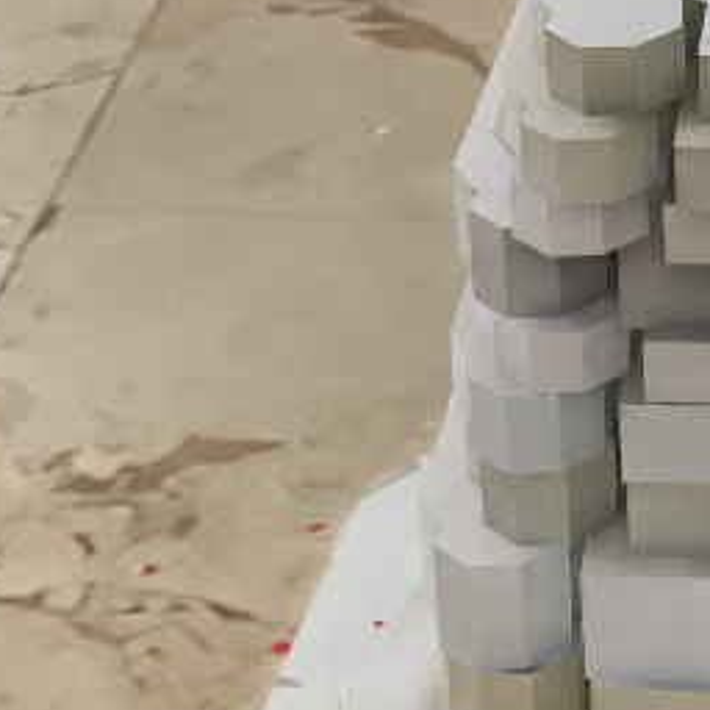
i need the depth for the surface at (x=675, y=65)
Answer in feet. Roughly is fine.
Answer: 6
i need the depth for the surface at (x=397, y=619)
Answer in feet. Roughly is fine.
Answer: 7
i need the depth for the surface at (x=619, y=98)
Answer in feet. Roughly is fine.
Answer: 6
i need the depth for the surface at (x=553, y=223)
Answer in feet. Roughly is fine.
Answer: 6
i need the depth for the surface at (x=697, y=140)
Answer in feet. Roughly is fine.
Answer: 6
i need the depth for the surface at (x=705, y=431)
Answer in feet. Roughly is fine.
Answer: 6
